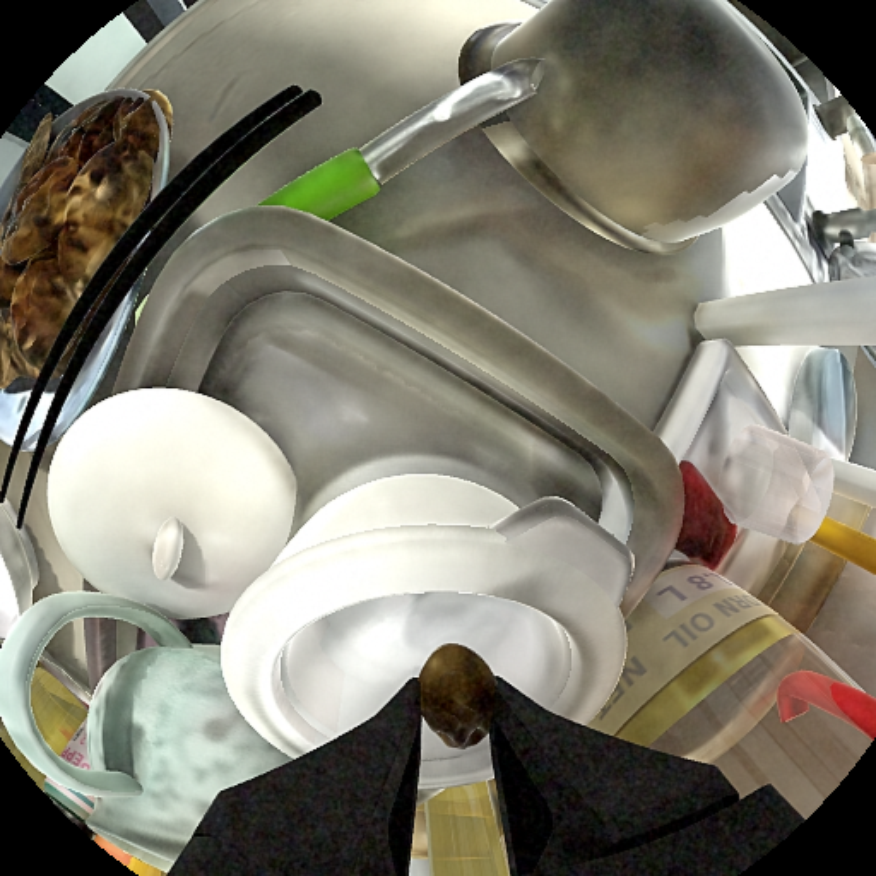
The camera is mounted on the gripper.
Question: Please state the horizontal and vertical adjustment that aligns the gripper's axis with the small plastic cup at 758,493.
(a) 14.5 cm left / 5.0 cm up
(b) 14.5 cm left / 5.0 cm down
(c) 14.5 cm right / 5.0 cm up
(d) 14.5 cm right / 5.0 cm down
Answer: (c) 14.5 cm right / 5.0 cm up

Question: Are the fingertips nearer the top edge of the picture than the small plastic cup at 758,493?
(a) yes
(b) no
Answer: (b) no

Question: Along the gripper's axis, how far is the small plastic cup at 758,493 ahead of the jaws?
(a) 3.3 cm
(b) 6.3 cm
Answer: (a) 3.3 cm

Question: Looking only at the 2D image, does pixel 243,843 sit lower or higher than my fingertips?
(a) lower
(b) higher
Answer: (a) lower

